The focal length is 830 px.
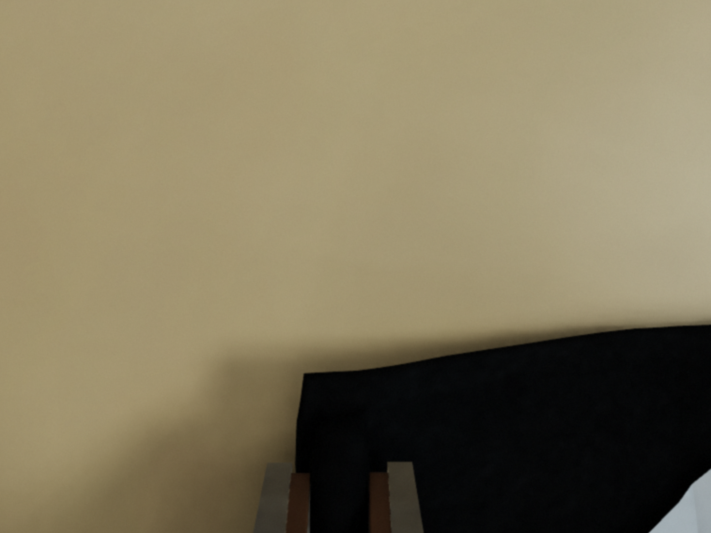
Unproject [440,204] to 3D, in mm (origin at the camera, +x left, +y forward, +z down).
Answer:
(-17, 167, -13)

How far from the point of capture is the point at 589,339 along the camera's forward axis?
15.6 cm

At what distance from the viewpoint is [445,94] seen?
167 millimetres

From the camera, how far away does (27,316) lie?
167mm

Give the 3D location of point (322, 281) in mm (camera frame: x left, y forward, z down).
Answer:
(7, 167, 3)

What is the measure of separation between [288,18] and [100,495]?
0.104 m

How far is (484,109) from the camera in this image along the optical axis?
6.58 inches

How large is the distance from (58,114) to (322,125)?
0.176 feet

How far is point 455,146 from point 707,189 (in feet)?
0.169

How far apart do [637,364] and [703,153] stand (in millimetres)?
45

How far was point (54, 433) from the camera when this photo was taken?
166 mm

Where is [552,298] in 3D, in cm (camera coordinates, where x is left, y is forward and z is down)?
(-4.0, 16.7, 0.7)

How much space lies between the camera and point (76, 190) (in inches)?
6.58

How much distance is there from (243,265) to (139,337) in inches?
1.01

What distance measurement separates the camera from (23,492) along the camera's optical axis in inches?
6.55

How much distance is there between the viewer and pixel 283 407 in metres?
0.166

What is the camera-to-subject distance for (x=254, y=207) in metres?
0.167

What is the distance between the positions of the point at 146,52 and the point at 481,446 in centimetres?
10.2
